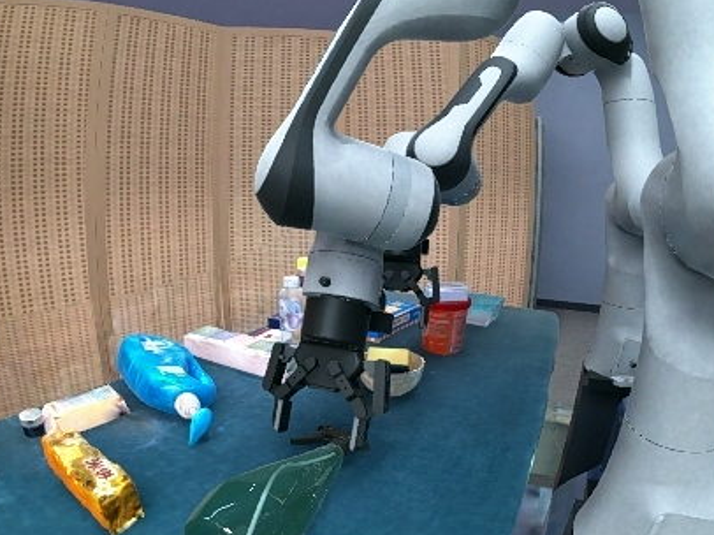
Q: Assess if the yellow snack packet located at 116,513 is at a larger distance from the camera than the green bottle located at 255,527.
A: Yes
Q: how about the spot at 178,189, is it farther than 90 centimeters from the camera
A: Yes
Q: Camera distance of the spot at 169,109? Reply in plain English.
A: The distance between the lens and the spot at 169,109 is 130.5 centimeters.
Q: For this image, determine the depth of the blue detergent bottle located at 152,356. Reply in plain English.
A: Looking through the camera, the blue detergent bottle located at 152,356 is about 65.1 centimeters away.
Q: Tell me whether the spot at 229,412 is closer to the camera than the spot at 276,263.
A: Yes
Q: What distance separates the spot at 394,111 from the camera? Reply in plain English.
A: From the viewpoint of this photo, the spot at 394,111 is 152.2 centimeters away.
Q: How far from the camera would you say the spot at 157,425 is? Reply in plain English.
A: From the lens, the spot at 157,425 is about 56.9 centimeters away.
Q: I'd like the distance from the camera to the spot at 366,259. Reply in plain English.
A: Along the camera's viewing axis, the spot at 366,259 is 45.5 centimeters out.
